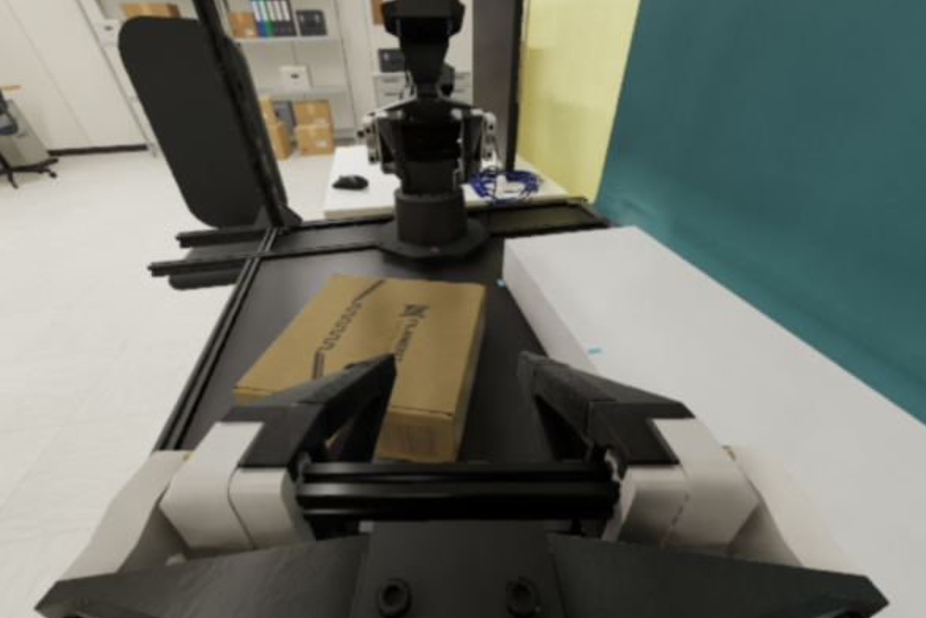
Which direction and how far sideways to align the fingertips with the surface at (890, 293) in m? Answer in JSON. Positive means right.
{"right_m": 0.404}

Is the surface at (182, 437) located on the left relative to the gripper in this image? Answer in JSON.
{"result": true}

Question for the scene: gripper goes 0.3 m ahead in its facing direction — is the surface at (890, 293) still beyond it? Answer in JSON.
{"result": false}

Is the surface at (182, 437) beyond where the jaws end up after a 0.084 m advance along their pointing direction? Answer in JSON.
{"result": true}

